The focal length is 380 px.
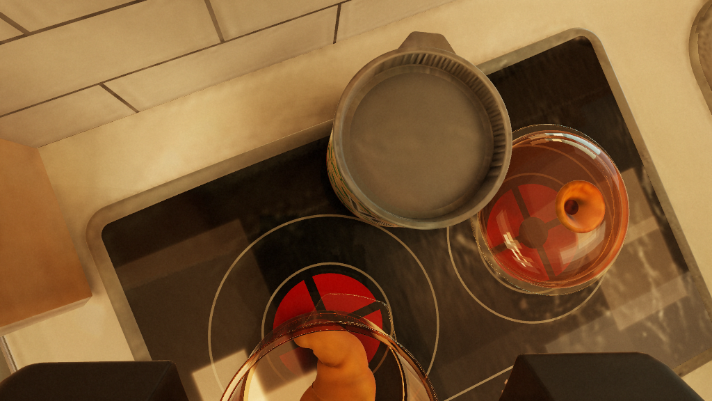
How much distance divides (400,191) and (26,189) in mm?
151

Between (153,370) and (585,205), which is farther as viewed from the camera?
(585,205)

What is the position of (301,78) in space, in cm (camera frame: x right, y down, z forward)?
(-2.7, -6.1, 19.0)

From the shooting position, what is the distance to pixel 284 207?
0.18 meters

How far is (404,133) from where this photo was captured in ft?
0.47

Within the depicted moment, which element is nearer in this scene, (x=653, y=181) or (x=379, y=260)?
(x=379, y=260)

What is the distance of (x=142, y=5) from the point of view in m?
0.11

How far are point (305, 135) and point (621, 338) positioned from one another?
0.19m

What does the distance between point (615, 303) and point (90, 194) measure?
26.5cm

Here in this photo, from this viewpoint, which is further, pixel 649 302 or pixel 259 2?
pixel 649 302

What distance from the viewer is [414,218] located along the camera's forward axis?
0.464 ft

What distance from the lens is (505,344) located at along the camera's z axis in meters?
0.19

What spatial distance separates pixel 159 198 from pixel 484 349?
171 mm

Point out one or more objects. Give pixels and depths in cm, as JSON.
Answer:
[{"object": "clear pot lid", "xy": [542, 209], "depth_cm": 18.0}]

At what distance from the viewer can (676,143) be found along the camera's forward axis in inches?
8.48

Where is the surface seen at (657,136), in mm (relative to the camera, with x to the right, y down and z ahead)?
(169, -36, 214)

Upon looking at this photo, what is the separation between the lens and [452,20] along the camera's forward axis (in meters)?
0.20

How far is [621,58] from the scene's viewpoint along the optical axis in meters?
0.21
